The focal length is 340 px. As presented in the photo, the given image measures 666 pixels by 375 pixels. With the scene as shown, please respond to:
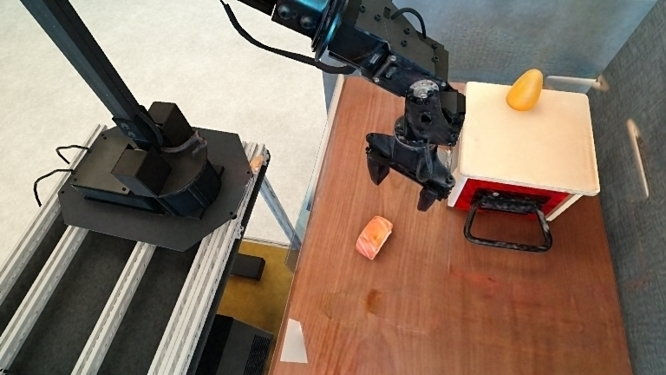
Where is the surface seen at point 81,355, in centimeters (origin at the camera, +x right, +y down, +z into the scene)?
(-30.5, 20.4, 40.9)

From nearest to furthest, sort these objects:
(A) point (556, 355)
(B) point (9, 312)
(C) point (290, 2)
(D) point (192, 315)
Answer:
(C) point (290, 2)
(A) point (556, 355)
(D) point (192, 315)
(B) point (9, 312)

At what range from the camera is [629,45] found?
17.95 inches

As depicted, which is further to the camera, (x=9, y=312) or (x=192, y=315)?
(x=9, y=312)

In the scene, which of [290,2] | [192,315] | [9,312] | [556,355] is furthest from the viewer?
[9,312]

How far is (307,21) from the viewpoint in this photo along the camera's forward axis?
8.35 inches

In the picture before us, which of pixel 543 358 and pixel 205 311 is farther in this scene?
pixel 205 311

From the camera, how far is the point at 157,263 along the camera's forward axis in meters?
0.498

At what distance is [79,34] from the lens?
271 millimetres

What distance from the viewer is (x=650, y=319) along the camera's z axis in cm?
35.6

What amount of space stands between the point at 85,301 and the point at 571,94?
2.334 feet

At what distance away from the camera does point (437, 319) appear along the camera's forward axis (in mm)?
402

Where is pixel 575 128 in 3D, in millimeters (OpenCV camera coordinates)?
(285, -70, 397)

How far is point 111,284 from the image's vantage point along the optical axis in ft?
1.605

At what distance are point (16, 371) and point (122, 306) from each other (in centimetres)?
16.2

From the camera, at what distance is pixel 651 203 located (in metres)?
0.377

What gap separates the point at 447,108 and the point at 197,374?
0.579 m

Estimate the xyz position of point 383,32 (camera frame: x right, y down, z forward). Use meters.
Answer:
(0.033, -0.100, 0.217)

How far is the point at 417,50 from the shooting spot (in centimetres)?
22.4

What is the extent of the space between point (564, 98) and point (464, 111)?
25.1cm

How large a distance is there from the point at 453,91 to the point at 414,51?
0.214 ft

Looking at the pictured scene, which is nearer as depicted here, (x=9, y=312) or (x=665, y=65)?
(x=665, y=65)

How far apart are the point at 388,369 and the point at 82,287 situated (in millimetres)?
445
